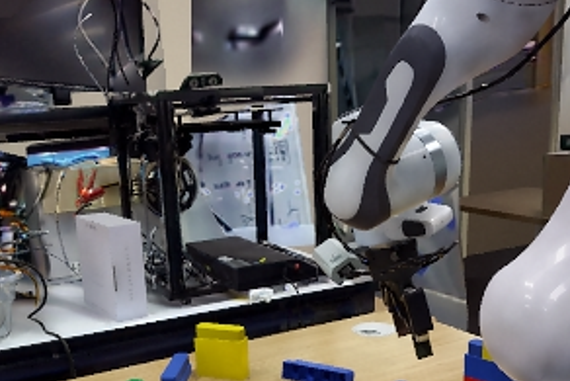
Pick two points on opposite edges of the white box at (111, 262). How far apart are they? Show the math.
Physical size ~ 25.2 cm
Opposite edges: (107, 213), (116, 322)
Apparent size = sqrt((116 - 107)**2 + (322 - 213)**2) = 109 px
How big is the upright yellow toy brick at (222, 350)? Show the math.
Physical size ~ 10.3 cm
Opposite edges: (222, 324), (222, 379)
Apparent size = 379 - 324 = 55 px
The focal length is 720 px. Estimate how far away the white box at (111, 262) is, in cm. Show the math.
Depth = focal length * physical size / apparent size = 720 * 25.2 / 109 = 166.5 cm
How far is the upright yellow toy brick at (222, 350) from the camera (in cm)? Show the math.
Depth = focal length * physical size / apparent size = 720 * 10.3 / 55 = 134.8 cm
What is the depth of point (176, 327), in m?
1.575
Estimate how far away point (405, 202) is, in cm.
84.0
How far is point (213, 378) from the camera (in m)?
1.332
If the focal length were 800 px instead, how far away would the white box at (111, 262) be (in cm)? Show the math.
Depth = focal length * physical size / apparent size = 800 * 25.2 / 109 = 185.0 cm
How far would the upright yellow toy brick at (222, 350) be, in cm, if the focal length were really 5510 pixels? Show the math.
Depth = focal length * physical size / apparent size = 5510 * 10.3 / 55 = 1031.9 cm
